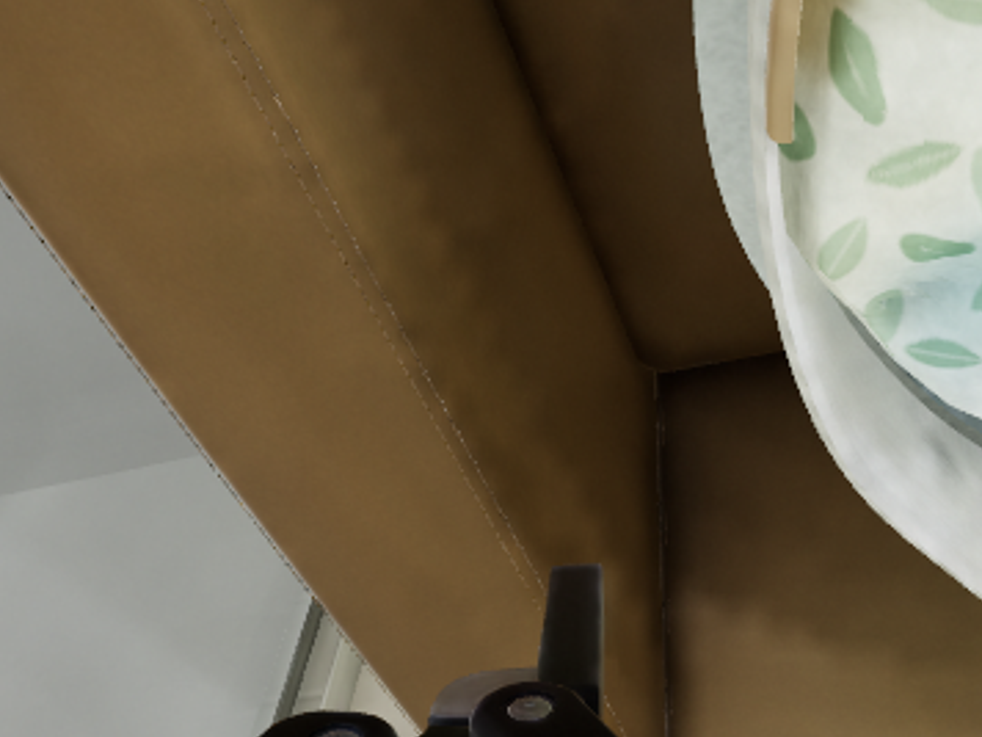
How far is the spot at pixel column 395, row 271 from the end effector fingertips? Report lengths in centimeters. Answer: 28.7
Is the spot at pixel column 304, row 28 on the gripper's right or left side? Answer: left
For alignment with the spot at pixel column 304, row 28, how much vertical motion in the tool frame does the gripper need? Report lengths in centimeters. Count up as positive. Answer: 8.3
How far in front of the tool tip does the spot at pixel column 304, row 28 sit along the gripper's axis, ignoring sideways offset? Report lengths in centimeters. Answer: 25.4
